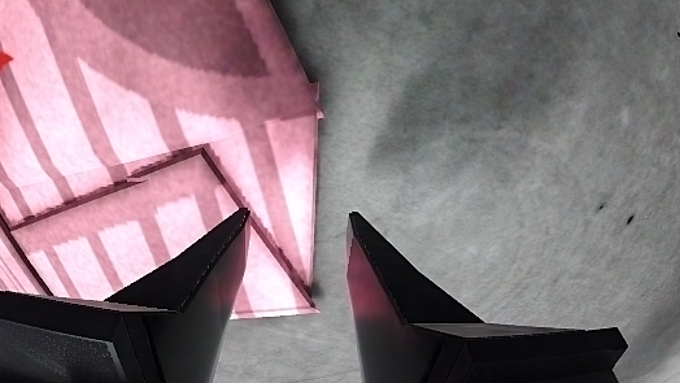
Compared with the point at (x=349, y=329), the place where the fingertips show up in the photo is higher.
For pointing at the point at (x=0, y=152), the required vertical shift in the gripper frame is up.
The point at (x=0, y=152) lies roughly 11.7 centimetres from the fingertips.
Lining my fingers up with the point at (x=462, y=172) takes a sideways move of 5.8 centimetres right.
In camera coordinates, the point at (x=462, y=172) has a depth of 14.2 centimetres.
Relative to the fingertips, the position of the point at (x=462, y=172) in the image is higher.
